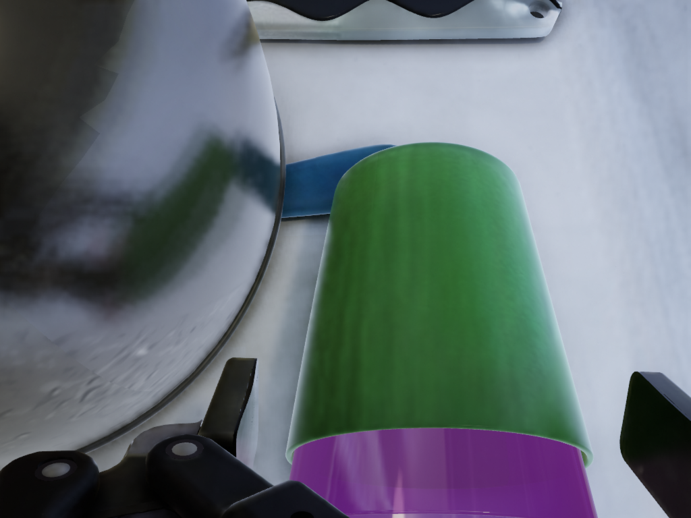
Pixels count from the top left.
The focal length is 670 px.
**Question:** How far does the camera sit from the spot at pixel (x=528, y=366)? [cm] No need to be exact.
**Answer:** 15

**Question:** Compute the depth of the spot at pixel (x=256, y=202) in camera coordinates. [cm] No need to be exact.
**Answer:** 19

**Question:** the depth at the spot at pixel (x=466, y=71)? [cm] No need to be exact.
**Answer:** 26

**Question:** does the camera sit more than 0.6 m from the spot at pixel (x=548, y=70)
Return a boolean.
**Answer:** false

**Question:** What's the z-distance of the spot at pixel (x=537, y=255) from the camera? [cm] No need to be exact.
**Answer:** 18

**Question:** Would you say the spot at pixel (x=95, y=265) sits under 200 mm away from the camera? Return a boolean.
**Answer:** true

